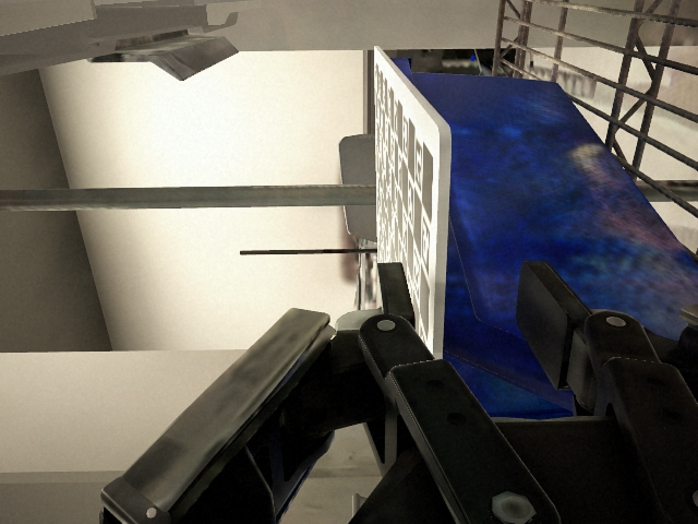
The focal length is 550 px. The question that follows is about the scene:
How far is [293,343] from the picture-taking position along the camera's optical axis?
4.25 inches

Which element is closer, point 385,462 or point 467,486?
point 467,486

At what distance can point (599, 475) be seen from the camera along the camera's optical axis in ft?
0.274

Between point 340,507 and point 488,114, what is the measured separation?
1867 millimetres

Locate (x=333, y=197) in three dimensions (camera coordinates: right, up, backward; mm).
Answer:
(-18, 74, -625)

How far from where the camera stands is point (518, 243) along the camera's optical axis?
0.851 ft

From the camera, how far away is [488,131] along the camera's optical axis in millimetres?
347

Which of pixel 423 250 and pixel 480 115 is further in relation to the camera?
pixel 480 115

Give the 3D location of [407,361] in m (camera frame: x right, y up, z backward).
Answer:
(0.012, -0.020, -0.108)

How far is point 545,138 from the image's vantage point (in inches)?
13.55

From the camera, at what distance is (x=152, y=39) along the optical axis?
9.14 inches

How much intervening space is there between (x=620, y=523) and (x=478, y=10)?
4.063 feet

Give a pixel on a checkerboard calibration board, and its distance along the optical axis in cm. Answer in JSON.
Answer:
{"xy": [417, 179], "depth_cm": 18.3}

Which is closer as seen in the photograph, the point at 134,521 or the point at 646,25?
the point at 134,521

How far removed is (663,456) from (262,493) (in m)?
0.057

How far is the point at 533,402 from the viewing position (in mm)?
333

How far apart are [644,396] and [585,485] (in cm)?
1.9

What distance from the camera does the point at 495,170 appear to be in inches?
12.21
